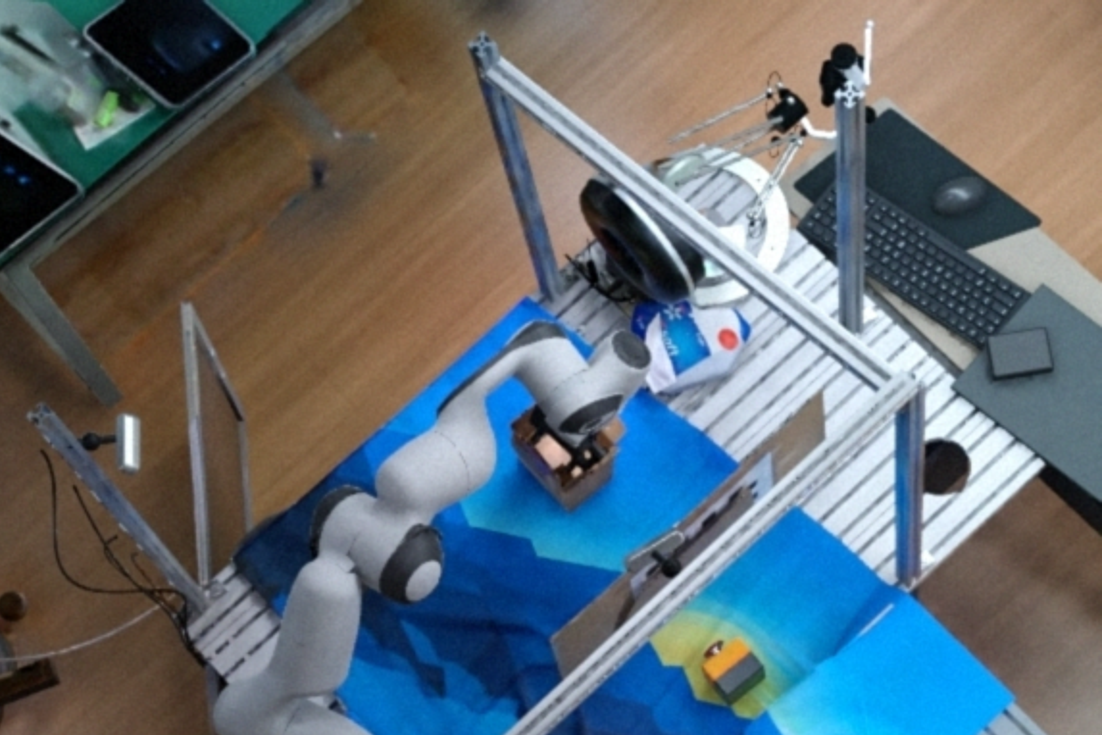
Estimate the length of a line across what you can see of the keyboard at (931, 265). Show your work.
Physical span ≈ 12.8 cm
Edge pixels: (907, 303), (948, 240)
Span in pixels = √((948 - 907)² + (303 - 240)²) = 75 px
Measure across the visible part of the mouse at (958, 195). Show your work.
Physical span ≈ 9.5 cm
Edge pixels: (932, 209), (984, 183)
Span in pixels = √((984 - 932)² + (209 - 183)²) = 58 px
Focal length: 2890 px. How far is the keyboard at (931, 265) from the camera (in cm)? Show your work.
Distance from the camera = focal length · physical span / span in pixels = 2890 · 12.8 / 75 = 493.2 cm
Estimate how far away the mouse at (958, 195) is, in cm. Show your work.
Distance from the camera = focal length · physical span / span in pixels = 2890 · 9.5 / 58 = 473.4 cm
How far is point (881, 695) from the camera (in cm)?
446.5
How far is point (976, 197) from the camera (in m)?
4.778
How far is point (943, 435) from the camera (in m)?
4.661
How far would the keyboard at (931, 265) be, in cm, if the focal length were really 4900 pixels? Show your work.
Distance from the camera = focal length · physical span / span in pixels = 4900 · 12.8 / 75 = 836.3 cm
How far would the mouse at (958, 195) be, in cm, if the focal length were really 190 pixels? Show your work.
Distance from the camera = focal length · physical span / span in pixels = 190 · 9.5 / 58 = 31.1 cm
